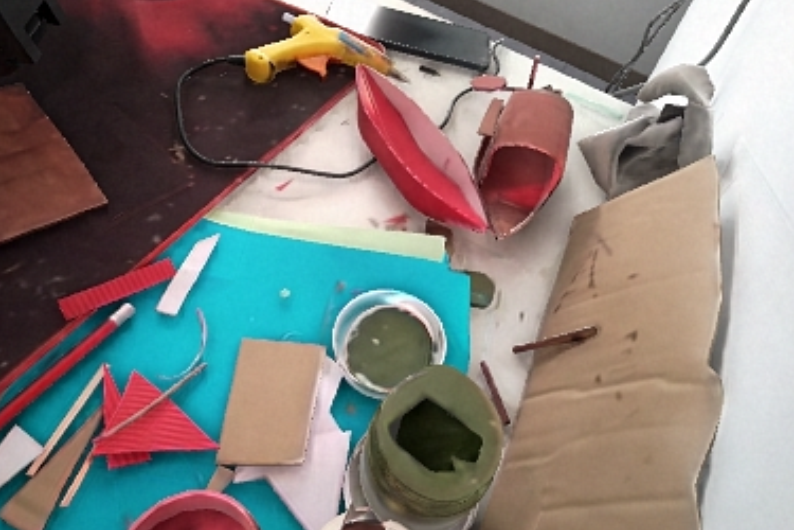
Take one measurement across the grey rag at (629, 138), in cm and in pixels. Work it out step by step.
Actual size ≈ 12.0 cm
Opposite edges: (584, 160), (711, 101)
Size in the image = √((711 - 584)² + (160 - 101)²) = 140 px
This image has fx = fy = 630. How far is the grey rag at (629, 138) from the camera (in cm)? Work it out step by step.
Depth = focal length × actual size / size in the image = 630 × 12.0 / 140 = 54.0 cm
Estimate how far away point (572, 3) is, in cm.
212.1
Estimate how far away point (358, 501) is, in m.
0.321
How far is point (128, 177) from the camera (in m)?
0.438
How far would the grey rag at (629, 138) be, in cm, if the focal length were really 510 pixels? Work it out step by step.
Depth = focal length × actual size / size in the image = 510 × 12.0 / 140 = 43.7 cm
